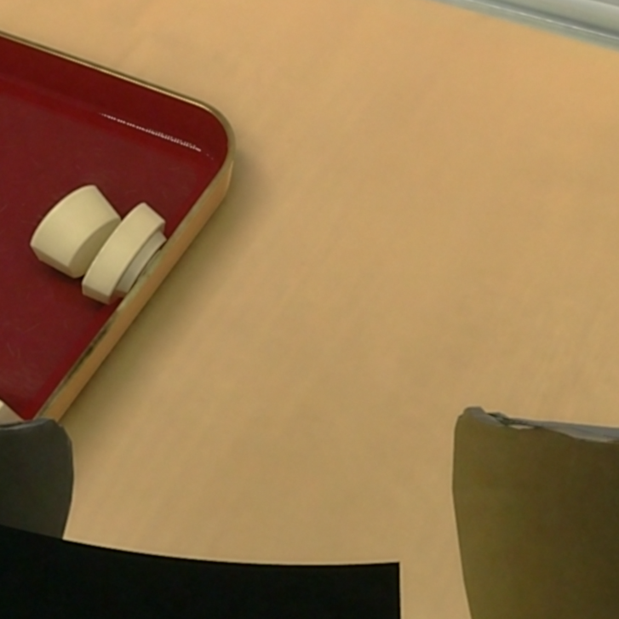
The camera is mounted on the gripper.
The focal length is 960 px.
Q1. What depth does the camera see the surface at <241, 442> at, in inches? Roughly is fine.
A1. Approx. 12 inches

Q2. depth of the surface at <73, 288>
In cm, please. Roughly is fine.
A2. Approx. 35 centimetres

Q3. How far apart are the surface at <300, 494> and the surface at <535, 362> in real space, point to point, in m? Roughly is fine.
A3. Approx. 0.09 metres

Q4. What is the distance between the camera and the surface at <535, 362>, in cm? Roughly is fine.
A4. Approx. 33 centimetres

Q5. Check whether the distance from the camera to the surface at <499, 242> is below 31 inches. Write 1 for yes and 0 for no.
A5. 1

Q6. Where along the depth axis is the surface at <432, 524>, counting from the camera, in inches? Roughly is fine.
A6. Approx. 12 inches

